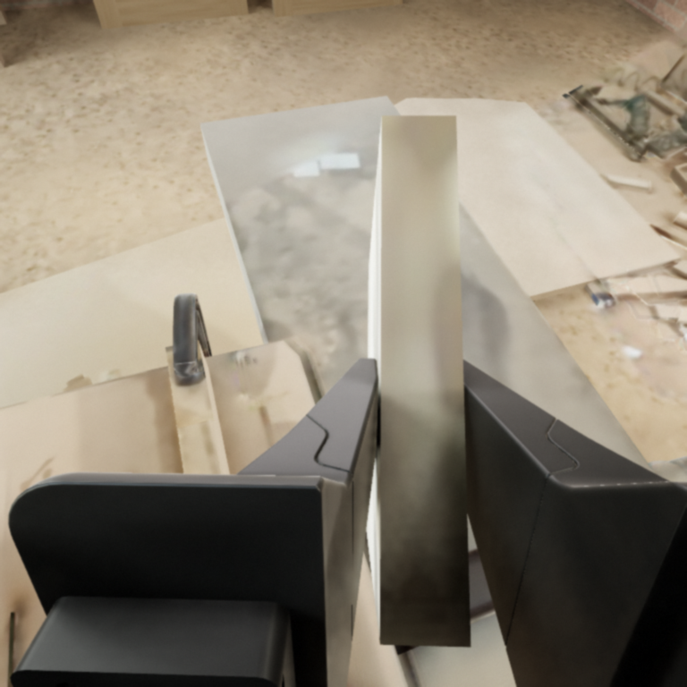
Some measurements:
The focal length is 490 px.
<question>depth from camera for the spot at pixel (227, 656)
1) 138 millimeters 2) 64 millimeters 3) 43 millimeters 4) 94 millimeters</question>
<answer>3)</answer>
<question>Tell me the distance between the camera and the spot at pixel (127, 663).
1) 43 millimeters 2) 26 millimeters 3) 9 millimeters 4) 16 millimeters</question>
<answer>1)</answer>
<question>i need the depth for the wooden fence strip at (205, 433)
1) 166 millimeters 2) 253 millimeters 3) 386 millimeters</question>
<answer>3)</answer>
<question>How much further from the lens than the spot at pixel (504, 309) is the spot at pixel (628, 284)?
1) 4295 millimeters 2) 1135 millimeters 3) 583 millimeters 4) 2208 millimeters</question>
<answer>2)</answer>
